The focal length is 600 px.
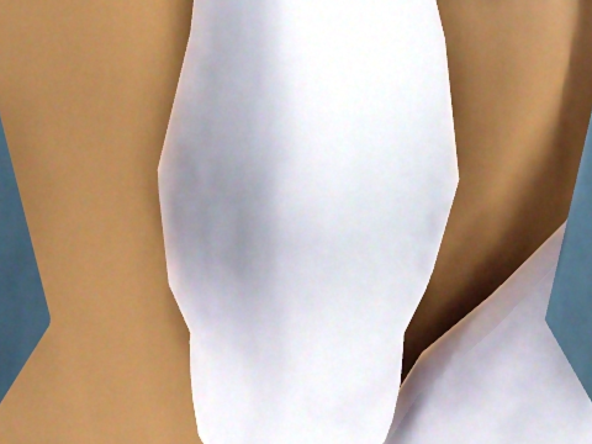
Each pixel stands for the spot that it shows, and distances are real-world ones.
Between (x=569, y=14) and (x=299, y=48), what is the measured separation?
0.053 meters

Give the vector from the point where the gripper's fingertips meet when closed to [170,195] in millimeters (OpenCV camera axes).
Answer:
(-16, -3, 10)

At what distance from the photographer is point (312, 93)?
0.218 feet

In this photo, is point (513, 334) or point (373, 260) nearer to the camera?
point (373, 260)

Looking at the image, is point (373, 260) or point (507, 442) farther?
point (507, 442)

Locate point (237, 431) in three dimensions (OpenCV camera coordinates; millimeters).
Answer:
(-9, 34, 96)

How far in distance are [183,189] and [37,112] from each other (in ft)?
0.146

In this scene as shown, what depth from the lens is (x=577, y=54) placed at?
0.096 m

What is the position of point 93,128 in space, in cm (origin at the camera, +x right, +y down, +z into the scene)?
(-3.6, -1.6, 10.6)

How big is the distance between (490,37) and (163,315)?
0.279ft

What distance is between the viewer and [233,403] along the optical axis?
0.094m

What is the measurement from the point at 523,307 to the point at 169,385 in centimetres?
8.3

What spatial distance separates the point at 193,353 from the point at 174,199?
0.032 metres

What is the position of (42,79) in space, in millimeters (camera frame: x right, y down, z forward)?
(-43, -24, 102)

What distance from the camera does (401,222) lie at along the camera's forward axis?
0.075m

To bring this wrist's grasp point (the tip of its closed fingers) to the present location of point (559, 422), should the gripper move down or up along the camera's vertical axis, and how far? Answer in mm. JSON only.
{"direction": "down", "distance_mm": 32}

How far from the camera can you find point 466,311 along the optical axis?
126 mm

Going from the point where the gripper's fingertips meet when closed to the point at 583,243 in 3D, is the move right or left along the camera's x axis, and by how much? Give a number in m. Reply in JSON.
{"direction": "right", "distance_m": 0.031}

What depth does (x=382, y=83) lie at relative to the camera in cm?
6.7

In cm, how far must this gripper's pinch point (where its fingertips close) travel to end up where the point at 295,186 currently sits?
0.4

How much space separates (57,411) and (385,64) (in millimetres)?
123

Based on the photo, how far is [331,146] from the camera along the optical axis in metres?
0.069

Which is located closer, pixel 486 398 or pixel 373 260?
pixel 373 260

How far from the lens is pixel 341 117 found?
6.8 centimetres

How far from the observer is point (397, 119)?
7.0 centimetres
